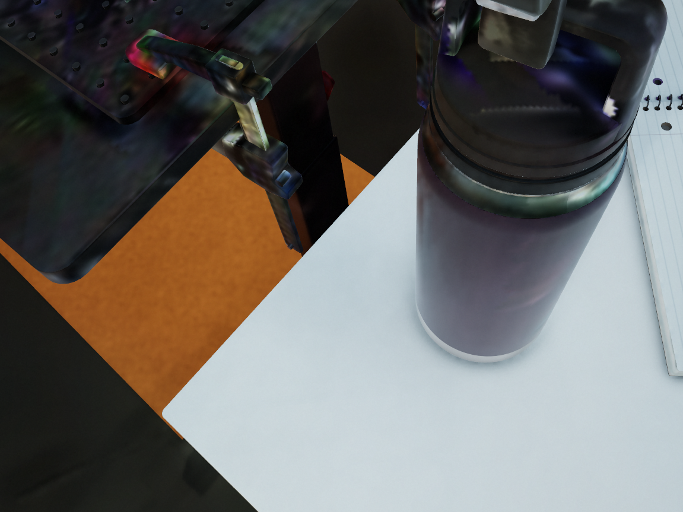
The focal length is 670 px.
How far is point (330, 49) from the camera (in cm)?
153.2
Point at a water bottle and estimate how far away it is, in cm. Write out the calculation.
Pixel: (486, 304)
Opposite edges: (416, 225), (581, 256)
Size in the image = √((581 - 416)² + (256 - 225)²) = 168 px
Real size ≈ 7.7 cm
Depth = focal length · real size / size in the image = 670 · 7.7 / 168 = 30.7 cm
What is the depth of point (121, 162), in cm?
42.3
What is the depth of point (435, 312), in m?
0.40
